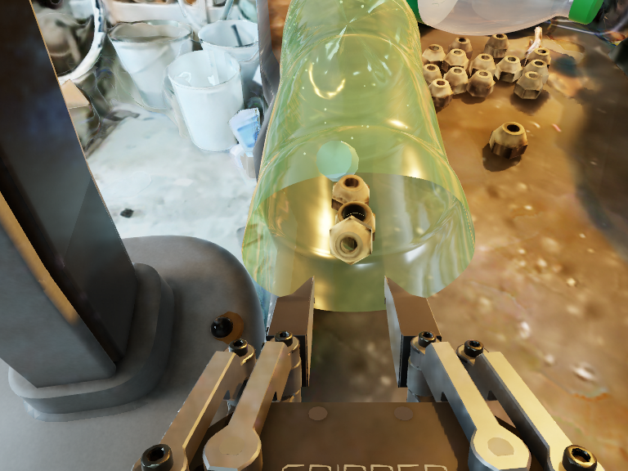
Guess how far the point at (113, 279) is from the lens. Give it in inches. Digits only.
25
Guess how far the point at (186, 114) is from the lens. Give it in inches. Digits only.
56
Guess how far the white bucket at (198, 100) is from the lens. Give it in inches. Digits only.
53
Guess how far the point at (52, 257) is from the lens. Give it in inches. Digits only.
19
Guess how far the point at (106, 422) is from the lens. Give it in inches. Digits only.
27
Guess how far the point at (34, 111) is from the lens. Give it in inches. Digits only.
17
